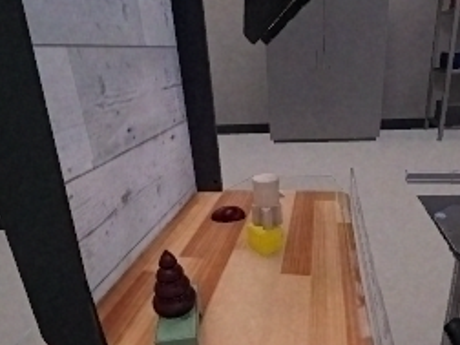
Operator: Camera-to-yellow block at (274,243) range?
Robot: Approx. 38.0 cm.
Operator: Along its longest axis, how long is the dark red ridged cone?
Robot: Approx. 4.0 cm.
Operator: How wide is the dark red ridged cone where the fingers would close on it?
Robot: Approx. 2.8 cm.
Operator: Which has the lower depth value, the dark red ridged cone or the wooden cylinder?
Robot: The dark red ridged cone.
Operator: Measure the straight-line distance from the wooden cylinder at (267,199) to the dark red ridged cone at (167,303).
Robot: Approx. 15.6 cm.
